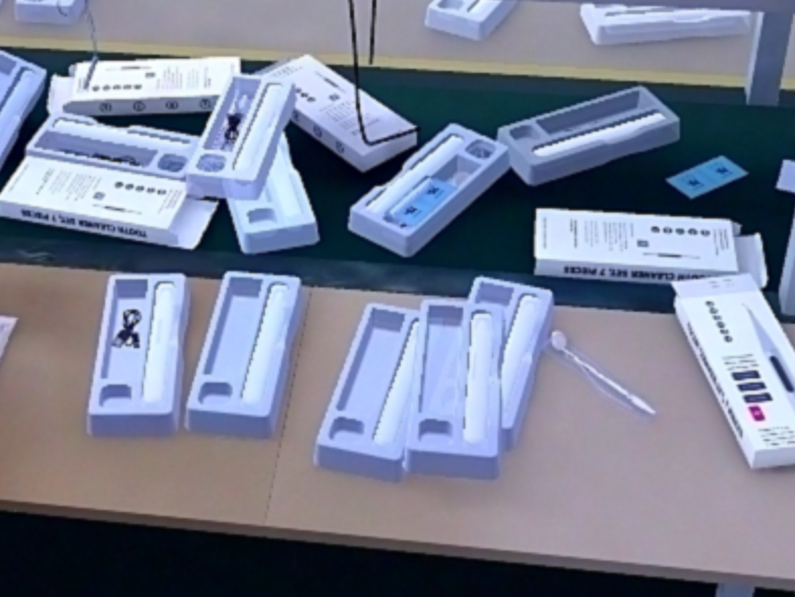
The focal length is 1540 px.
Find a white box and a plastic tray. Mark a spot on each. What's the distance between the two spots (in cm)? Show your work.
White box: pixel (61, 191), depth ≈ 203.5 cm
Plastic tray: pixel (124, 294), depth ≈ 188.8 cm
Gap in the image plane ≈ 15.4 cm
Depth gap = 203.5 - 188.8 = 14.7 cm
Total distance = √(gap in the image plane² + depth gap²) = √(15.4² + 14.7²) = 21.3 cm
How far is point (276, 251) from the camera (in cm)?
196.5
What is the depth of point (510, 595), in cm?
245.5
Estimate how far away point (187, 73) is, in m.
2.243
